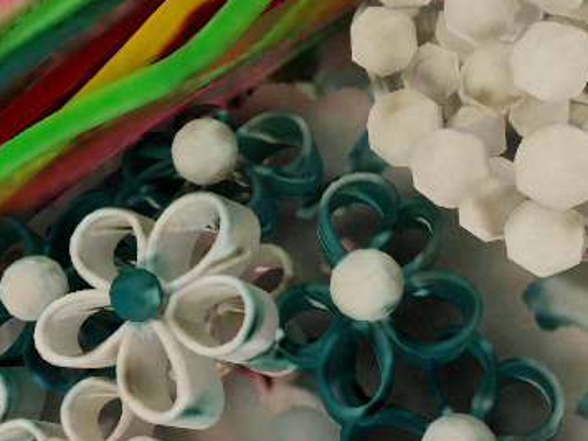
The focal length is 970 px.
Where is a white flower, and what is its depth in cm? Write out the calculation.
Position in the image: (218, 270)
Edges: (69, 250), (267, 349)
Size in pixels = sqrt((267 - 69)^2 + (349 - 250)^2) = 221 px
True size: about 4.4 cm
Depth = focal length * true size / size in pixels = 970 * 4.4 / 221 = 19.3 cm
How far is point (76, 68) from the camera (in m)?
0.21
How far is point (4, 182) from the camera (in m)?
0.21
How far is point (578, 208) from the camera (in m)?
0.16
